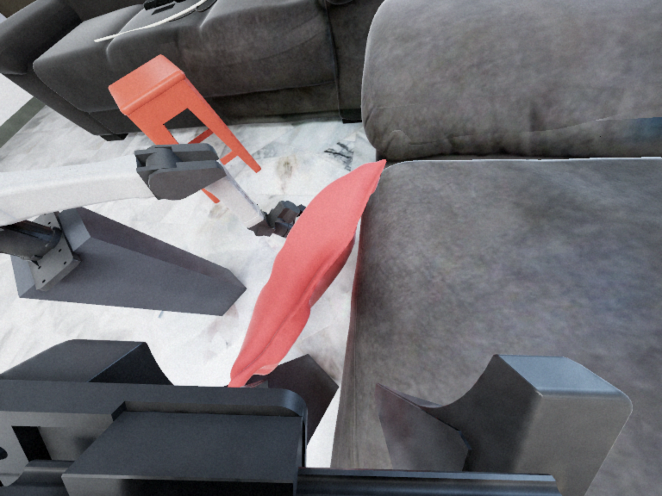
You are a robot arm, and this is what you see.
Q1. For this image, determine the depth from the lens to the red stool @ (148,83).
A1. 66.6 cm

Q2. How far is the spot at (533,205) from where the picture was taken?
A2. 25.1 cm

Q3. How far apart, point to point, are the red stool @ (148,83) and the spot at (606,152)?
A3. 117.6 cm

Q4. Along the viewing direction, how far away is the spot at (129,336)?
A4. 82.0 cm

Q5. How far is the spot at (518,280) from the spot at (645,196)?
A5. 20.1 cm

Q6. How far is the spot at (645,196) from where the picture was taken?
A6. 23.6 cm

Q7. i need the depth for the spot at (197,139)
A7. 103.3 cm

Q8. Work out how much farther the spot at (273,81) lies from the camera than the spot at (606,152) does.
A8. 63.2 cm

